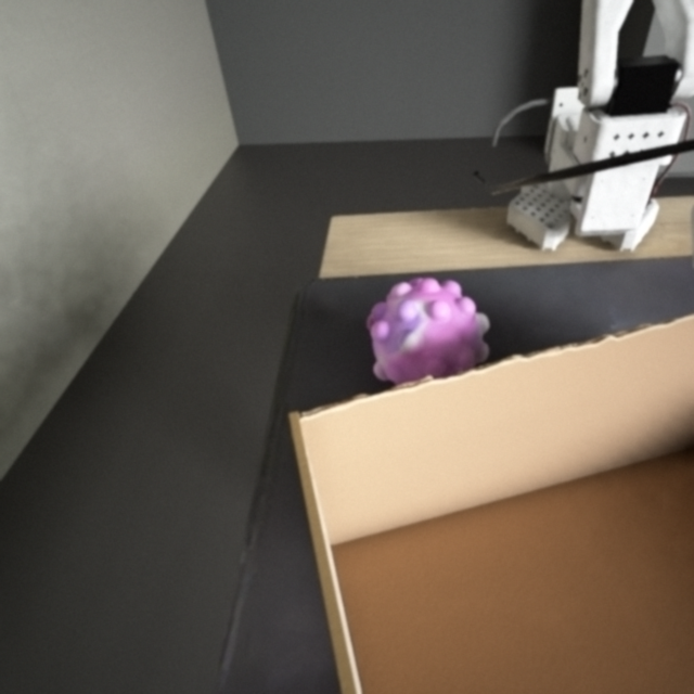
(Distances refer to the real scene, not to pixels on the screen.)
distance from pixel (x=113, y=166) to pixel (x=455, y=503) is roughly one hundred eighty-six centimetres
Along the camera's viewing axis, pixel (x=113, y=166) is one hundred sixty-nine centimetres out.
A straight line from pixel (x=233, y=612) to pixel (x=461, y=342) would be fifteen centimetres long.
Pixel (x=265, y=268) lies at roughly one hundred eighty-five centimetres from the camera.
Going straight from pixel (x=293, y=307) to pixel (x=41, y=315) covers one hundred twenty-eight centimetres.
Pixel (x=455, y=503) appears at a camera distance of twenty-one centimetres.
